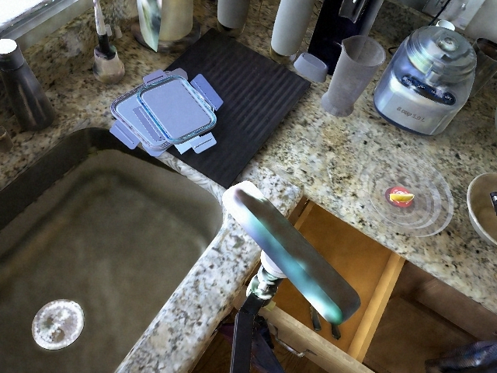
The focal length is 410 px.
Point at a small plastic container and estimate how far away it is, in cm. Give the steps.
Position in the image: (304, 64)
Edge pixels: (297, 58), (326, 76)
Size in the image = √((326 − 297)² + (76 − 58)²) = 34 px
Real size ≈ 9.1 cm
Depth = focal length × real size / size in the image = 410 × 9.1 / 34 = 109.7 cm
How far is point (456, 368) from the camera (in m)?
1.02
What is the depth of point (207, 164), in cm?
89.9
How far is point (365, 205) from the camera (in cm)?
92.3
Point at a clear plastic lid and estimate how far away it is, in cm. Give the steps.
Position in the image: (413, 176)
Edge pixels: (370, 157), (442, 229)
Size in the image = √((442 − 370)² + (229 − 157)²) = 102 px
Real size ≈ 22.1 cm
Depth = focal length × real size / size in the image = 410 × 22.1 / 102 = 88.8 cm
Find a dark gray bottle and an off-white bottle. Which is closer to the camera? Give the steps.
Dark gray bottle: at (19, 85), depth ≈ 78.8 cm
Off-white bottle: at (298, 18), depth ≈ 98.4 cm
Compare the depths: 78.8 < 98.4
Closer to the camera: dark gray bottle
